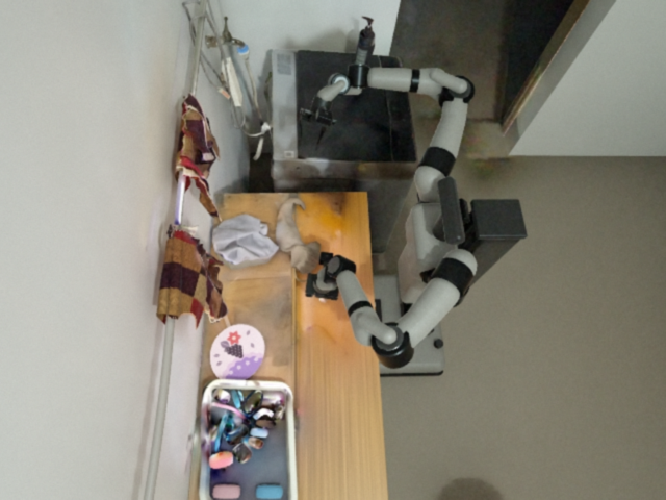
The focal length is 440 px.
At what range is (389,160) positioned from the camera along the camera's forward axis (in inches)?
64.22

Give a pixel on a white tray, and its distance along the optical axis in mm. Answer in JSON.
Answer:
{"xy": [280, 454], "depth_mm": 1246}

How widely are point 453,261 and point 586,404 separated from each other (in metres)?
1.63

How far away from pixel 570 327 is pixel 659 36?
1402 mm

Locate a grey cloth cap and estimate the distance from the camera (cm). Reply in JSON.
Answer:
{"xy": [232, 240], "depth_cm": 143.9}

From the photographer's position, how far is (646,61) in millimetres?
2071

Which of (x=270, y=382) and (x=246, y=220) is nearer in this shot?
(x=270, y=382)

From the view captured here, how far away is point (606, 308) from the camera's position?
235.8cm

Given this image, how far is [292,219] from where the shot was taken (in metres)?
1.56

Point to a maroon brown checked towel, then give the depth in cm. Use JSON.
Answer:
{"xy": [186, 277], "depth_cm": 91.4}

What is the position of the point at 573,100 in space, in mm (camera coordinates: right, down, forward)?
(1253, -778, 2294)

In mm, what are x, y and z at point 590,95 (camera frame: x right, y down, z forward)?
(1320, -793, 2263)

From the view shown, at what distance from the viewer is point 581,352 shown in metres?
2.26

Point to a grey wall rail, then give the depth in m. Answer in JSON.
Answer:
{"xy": [159, 423], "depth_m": 0.770}

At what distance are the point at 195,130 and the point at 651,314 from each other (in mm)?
2504

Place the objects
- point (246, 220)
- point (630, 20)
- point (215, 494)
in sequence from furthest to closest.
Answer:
point (630, 20) → point (246, 220) → point (215, 494)

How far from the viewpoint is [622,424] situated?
6.975ft

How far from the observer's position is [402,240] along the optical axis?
8.062 feet

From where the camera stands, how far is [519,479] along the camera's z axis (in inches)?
78.97

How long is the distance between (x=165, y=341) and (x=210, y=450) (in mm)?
572

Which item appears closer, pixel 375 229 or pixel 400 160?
pixel 400 160

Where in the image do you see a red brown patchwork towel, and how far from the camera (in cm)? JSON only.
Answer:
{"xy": [199, 156], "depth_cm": 104.9}
